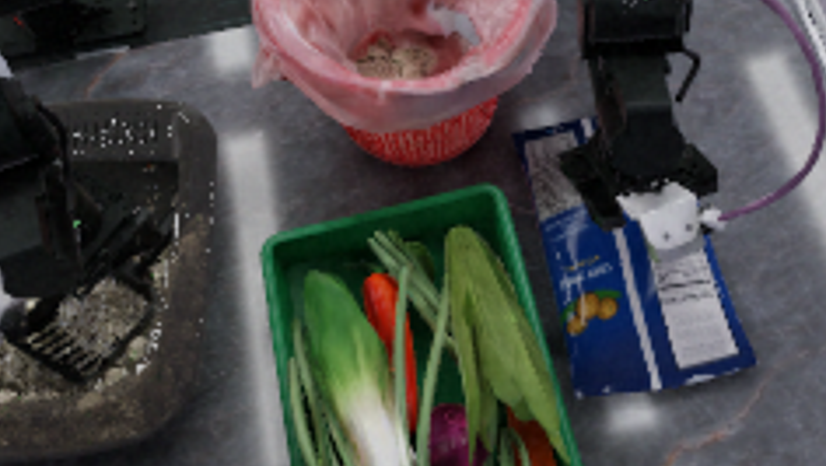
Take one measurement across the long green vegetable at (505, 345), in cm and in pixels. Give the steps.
Physical span ~ 7.5 cm
Opposite edges: (455, 352), (538, 341)
Apparent span = sqrt((538 - 455)**2 + (352 - 341)**2) = 84 px
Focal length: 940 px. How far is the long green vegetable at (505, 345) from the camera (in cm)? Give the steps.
Depth = focal length * physical span / apparent span = 940 * 7.5 / 84 = 83.9 cm
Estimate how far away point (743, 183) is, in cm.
102.7
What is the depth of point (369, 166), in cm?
103.5
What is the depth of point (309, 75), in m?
0.830
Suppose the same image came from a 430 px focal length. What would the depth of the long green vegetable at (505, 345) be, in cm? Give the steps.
Depth = focal length * physical span / apparent span = 430 * 7.5 / 84 = 38.4 cm
